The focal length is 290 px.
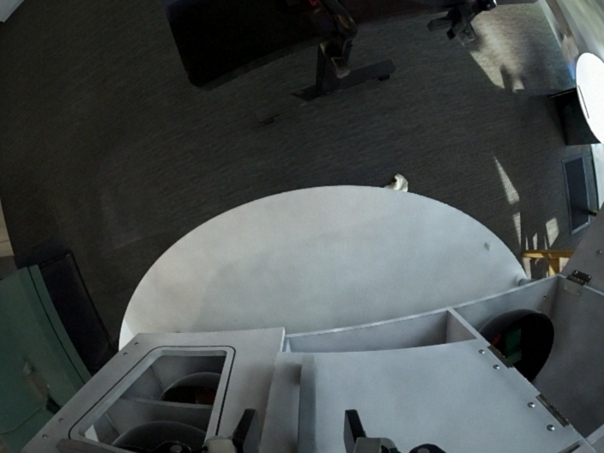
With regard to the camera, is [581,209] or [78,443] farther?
[581,209]

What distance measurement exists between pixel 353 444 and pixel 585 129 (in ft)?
5.68

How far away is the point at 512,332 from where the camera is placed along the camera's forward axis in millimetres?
352

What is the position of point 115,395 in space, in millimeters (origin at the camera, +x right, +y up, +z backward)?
(-219, -198, -243)

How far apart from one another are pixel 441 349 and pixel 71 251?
175.8 centimetres

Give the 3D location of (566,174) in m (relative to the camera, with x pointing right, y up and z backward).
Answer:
(1.483, 0.283, -1.089)

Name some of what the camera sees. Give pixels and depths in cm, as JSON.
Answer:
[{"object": "side table", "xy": [595, 111], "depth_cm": 70.6}, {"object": "orange-brown wooden furniture", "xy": [534, 253], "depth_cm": 109.2}]

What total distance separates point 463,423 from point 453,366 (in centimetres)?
7.9

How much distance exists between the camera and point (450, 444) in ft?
0.45

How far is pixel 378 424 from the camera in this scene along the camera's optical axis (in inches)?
6.73

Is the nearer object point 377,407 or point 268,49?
point 377,407

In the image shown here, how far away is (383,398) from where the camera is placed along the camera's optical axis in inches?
7.86

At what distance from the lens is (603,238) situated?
30.8 centimetres

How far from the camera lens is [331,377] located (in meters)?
0.23

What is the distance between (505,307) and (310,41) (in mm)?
488

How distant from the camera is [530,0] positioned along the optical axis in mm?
254

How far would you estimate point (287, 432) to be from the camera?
0.17 metres

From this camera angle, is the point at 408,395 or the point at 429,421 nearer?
the point at 429,421
